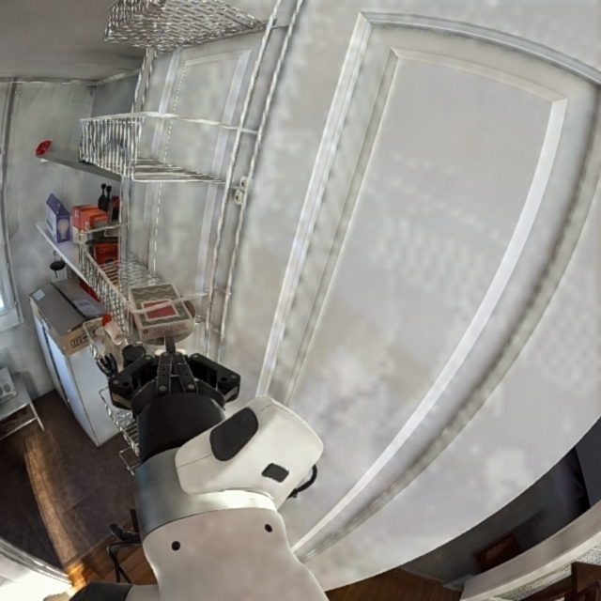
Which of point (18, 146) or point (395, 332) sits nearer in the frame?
point (395, 332)

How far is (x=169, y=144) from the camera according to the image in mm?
365

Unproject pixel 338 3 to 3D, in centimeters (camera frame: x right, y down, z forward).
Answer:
(3.6, -28.4, 17.4)

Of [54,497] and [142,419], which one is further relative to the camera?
[54,497]

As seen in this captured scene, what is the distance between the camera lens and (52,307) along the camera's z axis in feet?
3.374

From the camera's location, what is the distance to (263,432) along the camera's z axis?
0.445ft

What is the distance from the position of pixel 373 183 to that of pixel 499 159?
0.340 feet

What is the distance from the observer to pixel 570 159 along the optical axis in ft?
0.419

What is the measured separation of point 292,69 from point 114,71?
129.4 cm

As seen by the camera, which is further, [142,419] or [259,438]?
[142,419]

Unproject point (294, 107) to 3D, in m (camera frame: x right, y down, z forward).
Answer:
(-0.006, -0.184, 0.237)

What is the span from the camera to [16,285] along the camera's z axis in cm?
108.2

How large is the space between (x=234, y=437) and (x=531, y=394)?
0.225m

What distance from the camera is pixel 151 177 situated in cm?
25.3

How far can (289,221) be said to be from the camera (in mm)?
275

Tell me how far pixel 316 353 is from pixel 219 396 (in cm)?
11.1

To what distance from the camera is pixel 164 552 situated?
0.093 m
